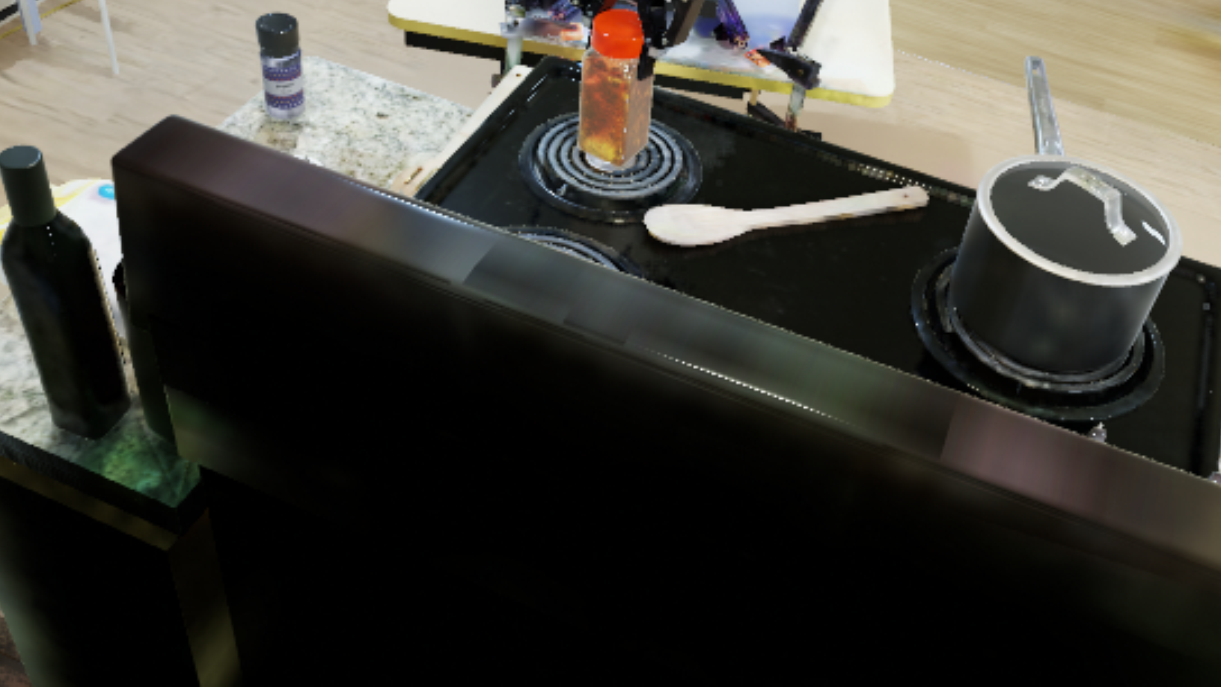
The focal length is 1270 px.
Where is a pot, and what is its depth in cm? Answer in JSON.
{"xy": [981, 284], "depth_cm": 111.3}
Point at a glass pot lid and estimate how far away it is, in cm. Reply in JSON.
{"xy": [1085, 212], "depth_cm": 109.9}
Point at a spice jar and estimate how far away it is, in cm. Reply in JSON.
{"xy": [613, 129], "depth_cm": 125.3}
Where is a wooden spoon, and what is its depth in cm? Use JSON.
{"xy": [708, 232], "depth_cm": 123.2}
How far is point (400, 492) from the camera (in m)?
0.89
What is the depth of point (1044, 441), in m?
0.69
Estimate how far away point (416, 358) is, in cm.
78.8
